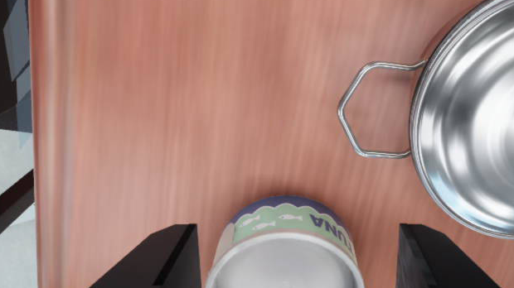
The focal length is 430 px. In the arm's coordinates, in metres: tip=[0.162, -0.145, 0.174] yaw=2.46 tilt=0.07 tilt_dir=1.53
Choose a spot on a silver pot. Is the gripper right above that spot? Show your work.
Silver pot: pixel (459, 22)
Spot straight below the gripper: (295, 142)
Offset right in the image ≈ 0.053 m
Offset up in the image ≈ 0.056 m
Image right, in the arm's axes = (cos(yaw), sin(yaw)) = (cos(2.46), sin(2.46)) = (-0.777, 0.630)
Image up, in the arm's axes = (-sin(yaw), cos(yaw)) = (-0.630, -0.777)
Move = offset right · image right + offset up · image up = 0.053 · (-0.777, 0.630) + 0.056 · (-0.630, -0.777) = (-0.076, -0.010) m
New position = tip + move = (0.162, -0.145) + (-0.076, -0.010) = (0.086, -0.155) m
Distance to move = √((-0.076)² + (-0.010)²) = 0.077 m
Lined up (within 0.02 m)? 0.077 ≥ 0.02, so no
